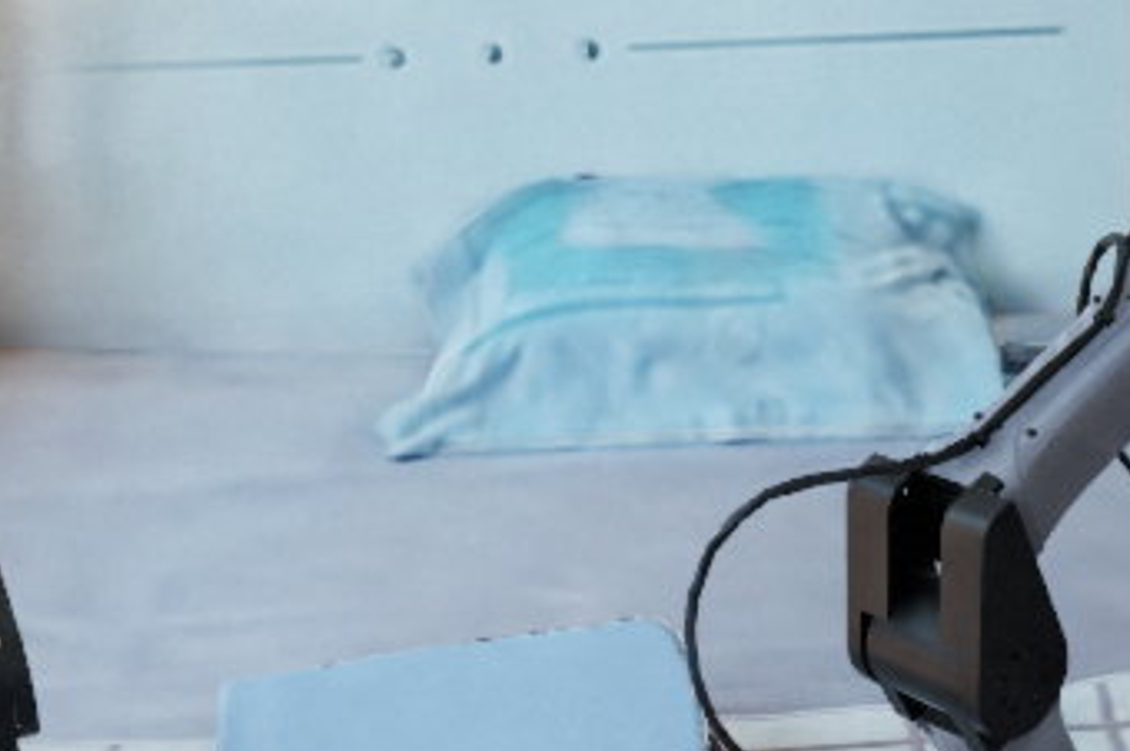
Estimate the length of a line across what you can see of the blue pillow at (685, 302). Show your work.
Physical size ≈ 71.5 cm
Edges: (425, 314), (986, 290)
Size in the image = √((986 - 425)² + (314 - 290)²) = 562 px
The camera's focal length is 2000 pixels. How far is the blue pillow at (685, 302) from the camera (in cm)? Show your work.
Distance = focal length × physical size / size in the image = 2000 × 71.5 / 562 = 254.4 cm
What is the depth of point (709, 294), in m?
2.37
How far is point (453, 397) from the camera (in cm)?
235.1
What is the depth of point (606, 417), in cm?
235.0
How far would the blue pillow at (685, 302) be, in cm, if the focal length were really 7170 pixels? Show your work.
Distance = focal length × physical size / size in the image = 7170 × 71.5 / 562 = 912.2 cm
